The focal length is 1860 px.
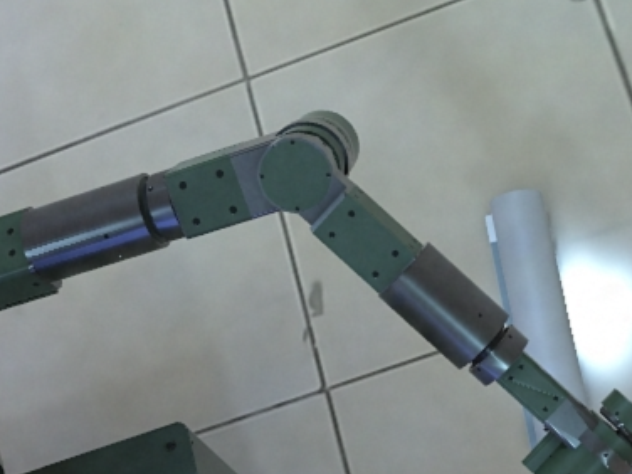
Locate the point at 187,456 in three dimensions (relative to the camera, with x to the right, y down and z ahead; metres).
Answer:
(-0.120, 0.205, 1.733)

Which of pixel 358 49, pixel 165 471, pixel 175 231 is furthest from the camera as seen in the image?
pixel 358 49

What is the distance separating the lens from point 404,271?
147.2cm

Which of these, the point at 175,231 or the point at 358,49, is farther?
the point at 358,49

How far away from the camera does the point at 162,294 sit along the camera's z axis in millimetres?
2097

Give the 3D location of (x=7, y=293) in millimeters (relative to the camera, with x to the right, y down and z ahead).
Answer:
(-269, 49, 1610)

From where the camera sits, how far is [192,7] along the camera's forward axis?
2.246 metres

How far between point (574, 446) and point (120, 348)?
28.87 inches

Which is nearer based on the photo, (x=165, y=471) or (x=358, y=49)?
(x=165, y=471)

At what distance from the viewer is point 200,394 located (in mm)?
2033

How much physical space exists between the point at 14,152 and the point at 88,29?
179 millimetres

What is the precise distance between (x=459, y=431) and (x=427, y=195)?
0.903 ft

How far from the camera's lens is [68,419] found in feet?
6.781

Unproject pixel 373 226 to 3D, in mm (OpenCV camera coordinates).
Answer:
(46, -9, 1475)

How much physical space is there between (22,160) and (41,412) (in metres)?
0.328

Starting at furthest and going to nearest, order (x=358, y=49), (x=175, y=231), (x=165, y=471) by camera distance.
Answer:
(x=358, y=49) > (x=165, y=471) > (x=175, y=231)

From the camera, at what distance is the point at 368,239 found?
1.479m

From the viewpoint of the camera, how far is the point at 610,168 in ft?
6.576

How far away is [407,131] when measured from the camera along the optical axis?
209.3cm

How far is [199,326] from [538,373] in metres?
0.658

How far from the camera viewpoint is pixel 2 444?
2077mm

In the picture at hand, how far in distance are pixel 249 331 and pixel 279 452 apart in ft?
0.483
